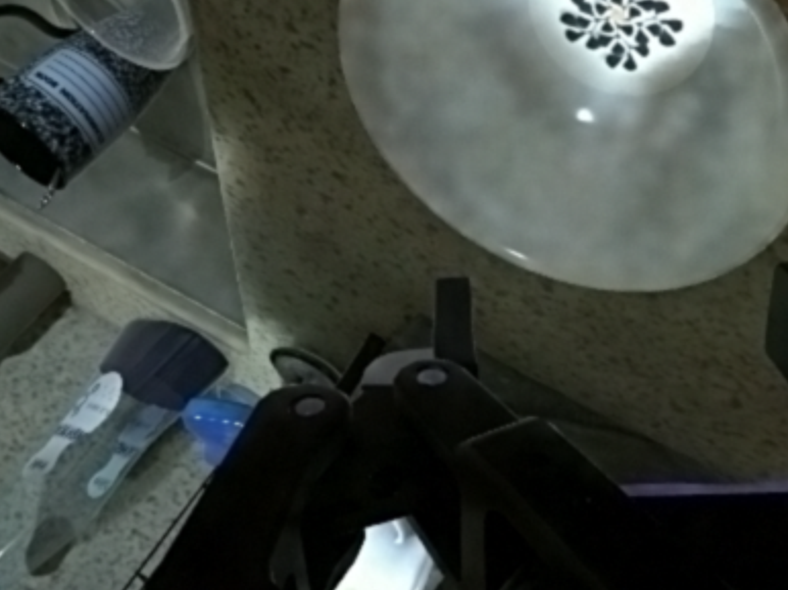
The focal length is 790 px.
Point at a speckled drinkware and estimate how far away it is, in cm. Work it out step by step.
Pixel: (109, 92)
Edges: (20, 171), (77, 28)
Size in pixels = sqrt((77 - 20)^2 + (171 - 28)^2) = 154 px
Physical size ≈ 12.6 cm
Distance from the camera = focal length * physical size / size in pixels = 790 * 12.6 / 154 = 64.6 cm
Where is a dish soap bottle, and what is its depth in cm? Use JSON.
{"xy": [174, 356], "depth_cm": 69.8}
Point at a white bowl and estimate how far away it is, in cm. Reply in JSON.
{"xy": [580, 3], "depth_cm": 27.2}
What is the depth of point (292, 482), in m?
0.100
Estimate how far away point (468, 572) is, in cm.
10.8
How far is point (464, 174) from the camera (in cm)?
29.6
